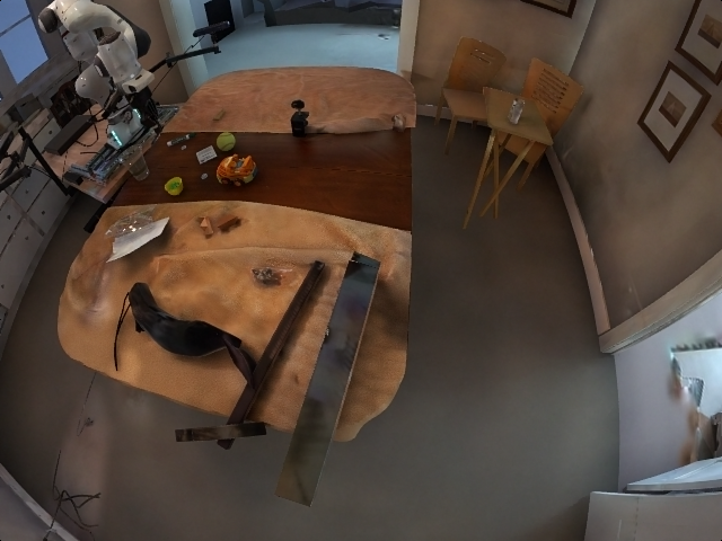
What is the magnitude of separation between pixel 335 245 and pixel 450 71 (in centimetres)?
186.4

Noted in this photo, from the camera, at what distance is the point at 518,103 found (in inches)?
41.54

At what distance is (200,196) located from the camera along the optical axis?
2.695 feet

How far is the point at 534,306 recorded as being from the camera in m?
1.471

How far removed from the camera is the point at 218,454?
1.088m

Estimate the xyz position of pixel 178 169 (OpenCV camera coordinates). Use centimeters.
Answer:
(-61.6, -34.1, 88.8)

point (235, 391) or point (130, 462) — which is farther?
point (130, 462)

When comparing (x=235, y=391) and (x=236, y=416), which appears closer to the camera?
(x=236, y=416)

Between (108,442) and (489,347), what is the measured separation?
198.5cm

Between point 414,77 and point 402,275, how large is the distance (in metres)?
2.057

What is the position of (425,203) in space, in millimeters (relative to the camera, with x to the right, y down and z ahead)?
(389, -402, 1805)

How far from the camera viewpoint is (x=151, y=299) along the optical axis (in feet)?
2.016

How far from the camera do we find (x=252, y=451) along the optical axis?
1.110 metres

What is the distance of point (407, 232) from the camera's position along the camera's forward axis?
0.757m

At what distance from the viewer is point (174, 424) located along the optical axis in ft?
3.726

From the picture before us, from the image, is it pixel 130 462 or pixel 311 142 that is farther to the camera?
pixel 130 462

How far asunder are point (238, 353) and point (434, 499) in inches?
42.28

